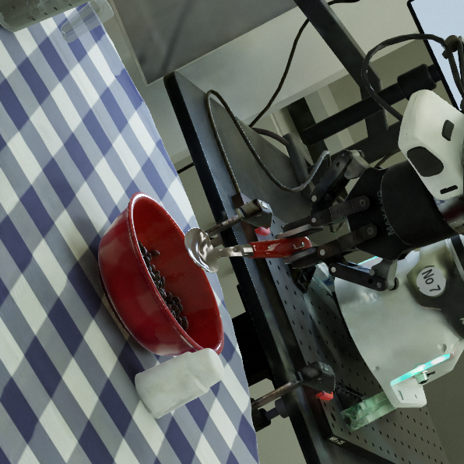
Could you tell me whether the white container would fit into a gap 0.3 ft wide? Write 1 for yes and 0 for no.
1
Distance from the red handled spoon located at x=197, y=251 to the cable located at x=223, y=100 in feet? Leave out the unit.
2
